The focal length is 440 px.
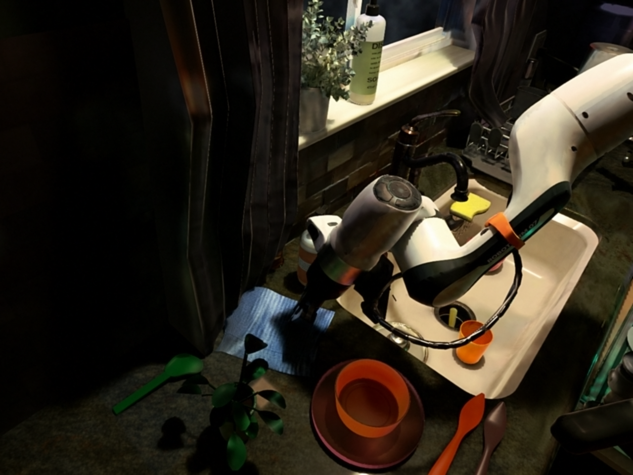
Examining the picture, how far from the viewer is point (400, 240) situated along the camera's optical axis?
2.176 ft

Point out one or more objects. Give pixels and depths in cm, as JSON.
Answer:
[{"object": "dark faucet", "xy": [408, 135], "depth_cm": 100.6}, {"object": "potted plant", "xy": [315, 103], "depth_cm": 83.0}, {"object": "green leafy plant", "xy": [230, 412], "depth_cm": 61.8}, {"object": "grey dish rack", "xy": [501, 169], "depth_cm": 132.6}, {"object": "orange utensil", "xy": [468, 418], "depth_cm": 71.6}, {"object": "orange bowl", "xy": [367, 414], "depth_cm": 71.1}]

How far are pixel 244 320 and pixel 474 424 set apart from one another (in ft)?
1.424

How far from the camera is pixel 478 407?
28.86 inches

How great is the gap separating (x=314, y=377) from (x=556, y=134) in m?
0.528

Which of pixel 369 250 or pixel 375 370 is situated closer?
pixel 369 250

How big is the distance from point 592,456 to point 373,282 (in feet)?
3.288

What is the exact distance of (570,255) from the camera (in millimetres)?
1236

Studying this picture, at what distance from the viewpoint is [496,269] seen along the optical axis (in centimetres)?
133.9

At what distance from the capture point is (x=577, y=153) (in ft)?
1.856

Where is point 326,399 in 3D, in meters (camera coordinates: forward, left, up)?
(0.733, -0.017, -0.270)

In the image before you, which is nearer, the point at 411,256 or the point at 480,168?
the point at 411,256

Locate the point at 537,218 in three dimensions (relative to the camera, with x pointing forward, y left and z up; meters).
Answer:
(0.580, -0.292, 0.025)

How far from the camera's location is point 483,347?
1.019 meters

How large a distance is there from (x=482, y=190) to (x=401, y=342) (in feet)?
1.929

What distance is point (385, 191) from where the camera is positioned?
60.1 centimetres

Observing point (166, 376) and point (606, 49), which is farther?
point (606, 49)

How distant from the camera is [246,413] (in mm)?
610
